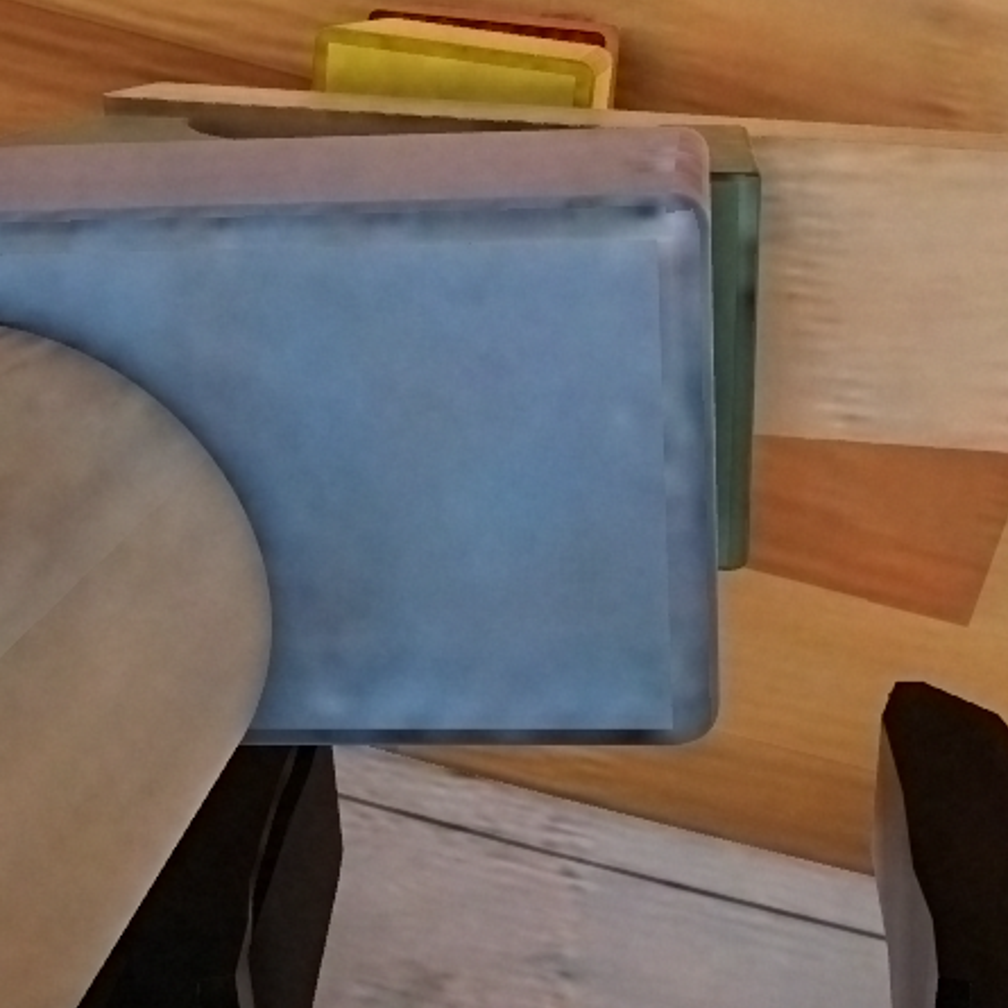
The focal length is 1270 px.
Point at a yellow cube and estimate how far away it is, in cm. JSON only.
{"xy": [374, 48], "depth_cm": 12.8}
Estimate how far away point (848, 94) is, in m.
0.184
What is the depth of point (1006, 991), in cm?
9.0
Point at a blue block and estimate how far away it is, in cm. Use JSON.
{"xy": [429, 499], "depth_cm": 6.0}
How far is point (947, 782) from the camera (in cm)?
11.0
